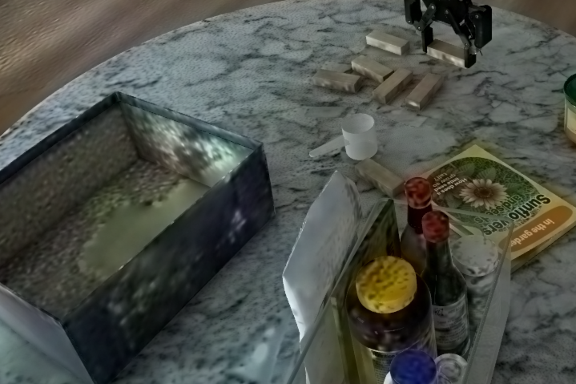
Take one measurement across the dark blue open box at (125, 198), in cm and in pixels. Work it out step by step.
Real size ≈ 32.7 cm
Edges: (4, 323), (203, 120)
Size in pixels = √((203 - 4)² + (323 - 120)²) = 284 px
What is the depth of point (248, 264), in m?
0.98
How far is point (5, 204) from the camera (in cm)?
101.4
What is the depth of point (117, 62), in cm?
141.9
